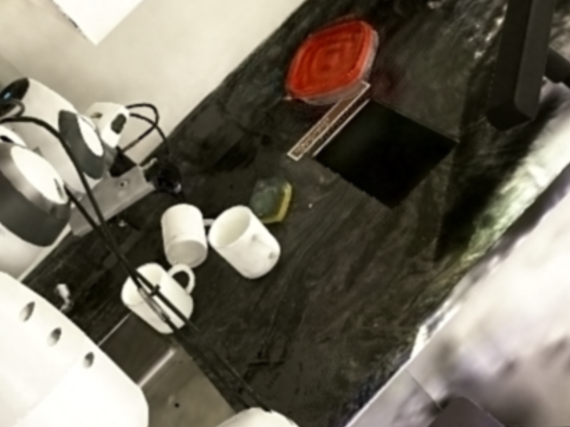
**Question:** how far the white mug at pixel <182, 240> from the sponge at pixel <273, 190>
Answer in a sentence.
**Answer:** The white mug at pixel <182, 240> and the sponge at pixel <273, 190> are 0.17 m apart.

**Question:** If I drew a straight line from the surface at <461, 391> to the container at pixel <357, 89>, how long would it be? Answer in a sentence.
**Answer:** The segment joining the surface at <461, 391> and the container at pixel <357, 89> has a length of 0.53 m.

**Question:** Report the depth value at the container at pixel <357, 89>. Answer in a sentence.
**Answer:** The depth at the container at pixel <357, 89> is 1.53 m.

**Question:** From the camera's point of view, is the sponge at pixel <273, 190> more than 2 m away?
**Answer:** No

**Question:** Does the white mug at pixel <182, 240> fall at a range of less than 2 m from the camera?
**Answer:** Yes

**Question:** need distance the surface at <552, 424> to the surface at <32, 370>
Answer in a sentence.
**Answer:** The segment joining the surface at <552, 424> and the surface at <32, 370> has a length of 0.99 m.

